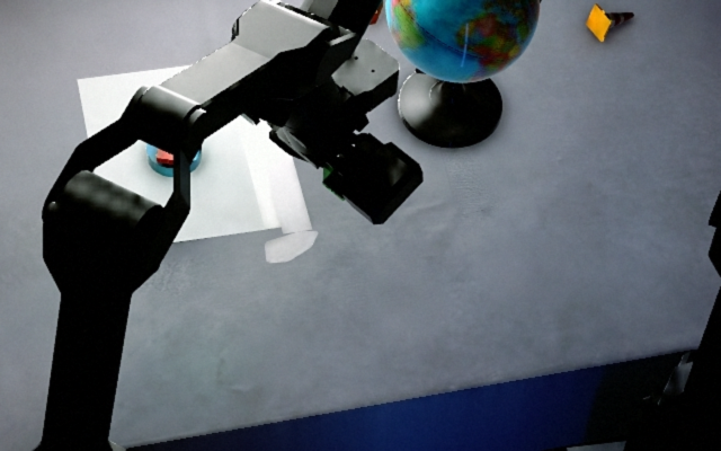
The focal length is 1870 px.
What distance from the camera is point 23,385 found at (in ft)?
5.293

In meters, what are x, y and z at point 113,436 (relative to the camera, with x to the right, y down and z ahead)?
(-0.210, 0.179, 1.587)

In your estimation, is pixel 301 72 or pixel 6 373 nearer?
pixel 301 72

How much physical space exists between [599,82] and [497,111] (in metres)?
0.115

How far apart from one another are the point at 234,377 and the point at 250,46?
0.352 meters

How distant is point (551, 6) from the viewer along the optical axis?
1900mm

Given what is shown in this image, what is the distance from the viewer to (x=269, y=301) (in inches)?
65.91

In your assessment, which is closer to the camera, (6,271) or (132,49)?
(6,271)

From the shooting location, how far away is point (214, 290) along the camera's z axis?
167.9cm

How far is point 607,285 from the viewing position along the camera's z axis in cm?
169.9

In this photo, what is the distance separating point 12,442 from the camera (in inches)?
62.19

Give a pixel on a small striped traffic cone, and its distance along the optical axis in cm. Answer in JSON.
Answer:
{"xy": [595, 20], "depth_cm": 187.2}

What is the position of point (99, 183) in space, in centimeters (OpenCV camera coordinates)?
(-17.7, -2.9, 126.7)

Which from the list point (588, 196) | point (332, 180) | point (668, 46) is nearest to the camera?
point (332, 180)

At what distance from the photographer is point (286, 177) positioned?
1757 mm

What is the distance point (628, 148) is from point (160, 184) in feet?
1.469

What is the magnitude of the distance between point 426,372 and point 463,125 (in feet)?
0.897

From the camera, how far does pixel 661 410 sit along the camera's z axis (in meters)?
1.457
